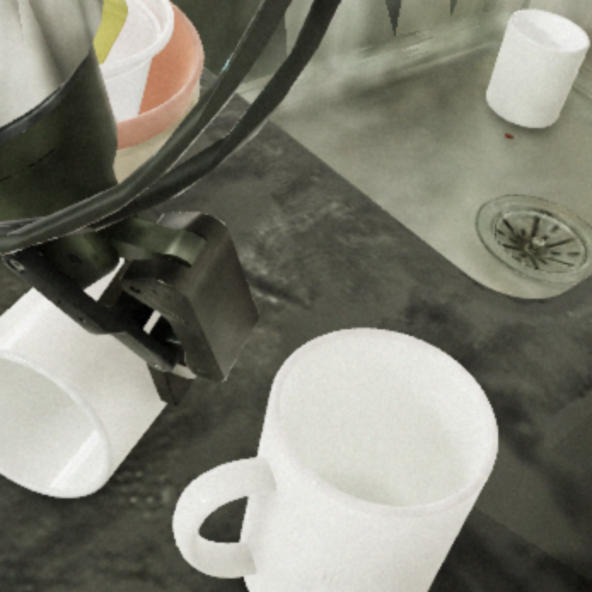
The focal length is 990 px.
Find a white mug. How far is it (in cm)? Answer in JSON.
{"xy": [371, 519], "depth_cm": 30.2}
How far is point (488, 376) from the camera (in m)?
0.485
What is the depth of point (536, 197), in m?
0.892
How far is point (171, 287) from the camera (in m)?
0.280
